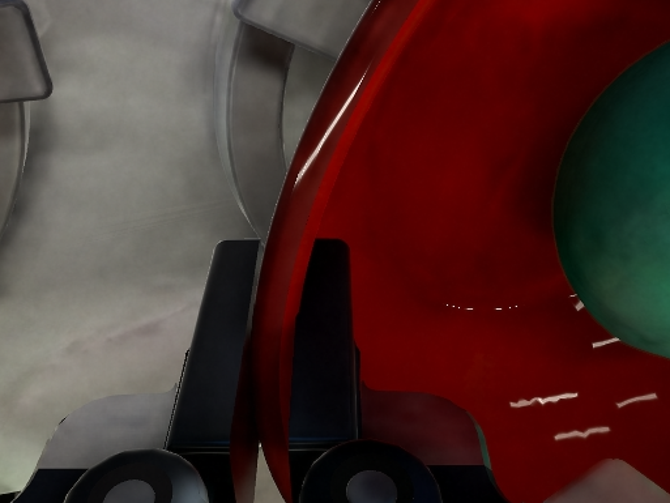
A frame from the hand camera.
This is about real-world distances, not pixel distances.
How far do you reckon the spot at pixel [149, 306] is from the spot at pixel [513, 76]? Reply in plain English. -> 0.108 m
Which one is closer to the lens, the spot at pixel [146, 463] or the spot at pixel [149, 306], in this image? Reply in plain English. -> The spot at pixel [146, 463], it seems.
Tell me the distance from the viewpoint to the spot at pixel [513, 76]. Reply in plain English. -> Its depth is about 0.130 m.
